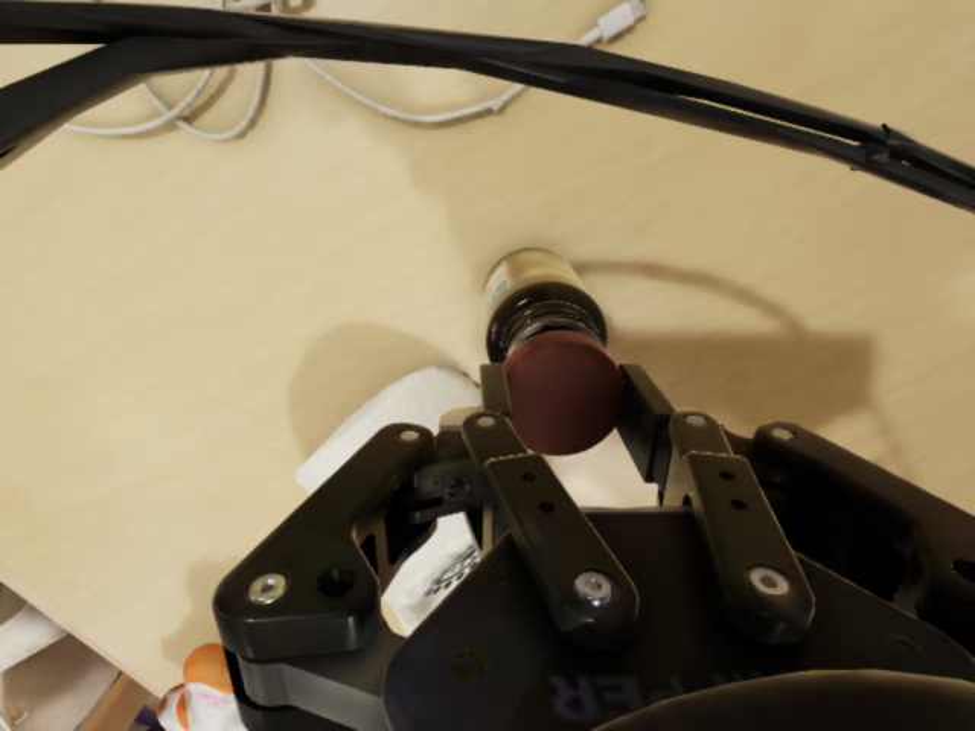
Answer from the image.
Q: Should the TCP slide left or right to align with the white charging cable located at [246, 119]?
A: Looks like left.
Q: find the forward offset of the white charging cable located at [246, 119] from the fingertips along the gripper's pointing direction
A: It's 0.089 metres.
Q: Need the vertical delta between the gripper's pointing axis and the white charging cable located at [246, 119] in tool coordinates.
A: 0.087 metres up in the tool frame.
